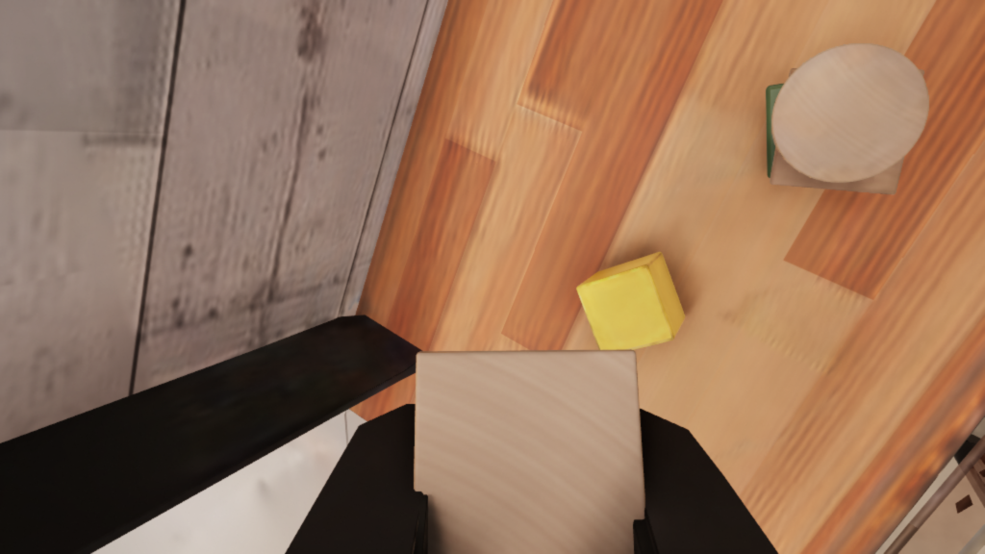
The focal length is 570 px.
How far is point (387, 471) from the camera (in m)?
0.074
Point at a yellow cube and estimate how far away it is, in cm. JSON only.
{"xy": [651, 301], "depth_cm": 20.3}
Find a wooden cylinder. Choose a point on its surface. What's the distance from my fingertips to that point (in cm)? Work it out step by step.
Where the fingertips would meet: pixel (521, 453), depth ≈ 9.3 cm
Wooden cylinder: pixel (880, 103), depth ≈ 11.5 cm
Forward = object depth − fingertip depth = 11.5 − 9.3 = 2.2 cm
Right of the fingertips ≈ 7.4 cm
Down from the fingertips ≈ -6.4 cm
Distance = √(forward² + right² + down²) = √(2.2² + 7.4² + (-6.4)²) = 10.0 cm
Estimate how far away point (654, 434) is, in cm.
8.2
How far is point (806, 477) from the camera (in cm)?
22.0
